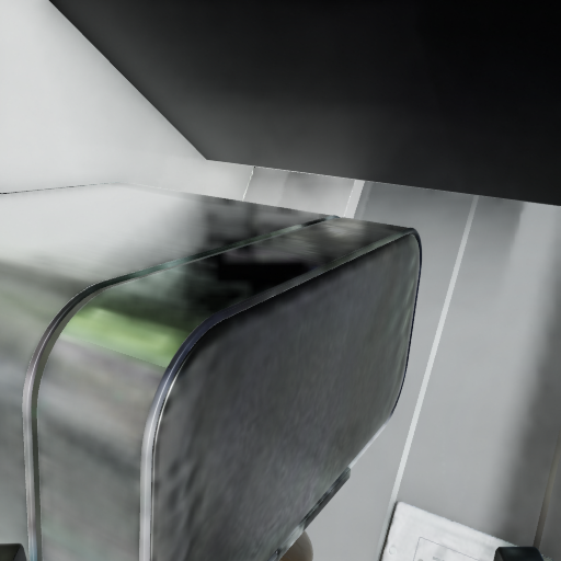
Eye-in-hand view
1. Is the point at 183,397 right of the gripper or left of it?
left
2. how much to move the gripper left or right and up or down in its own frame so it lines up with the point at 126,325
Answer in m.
left 0.041 m / up 0.013 m
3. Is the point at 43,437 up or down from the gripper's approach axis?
down
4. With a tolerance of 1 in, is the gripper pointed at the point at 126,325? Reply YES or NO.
NO
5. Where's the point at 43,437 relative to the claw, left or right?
left
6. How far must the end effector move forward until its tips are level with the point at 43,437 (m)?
approx. 0.050 m
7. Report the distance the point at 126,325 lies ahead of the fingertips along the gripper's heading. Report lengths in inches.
approx. 2.4 in
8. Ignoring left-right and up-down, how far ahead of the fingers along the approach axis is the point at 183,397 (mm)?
approx. 46 mm
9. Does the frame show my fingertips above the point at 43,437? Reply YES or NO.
NO
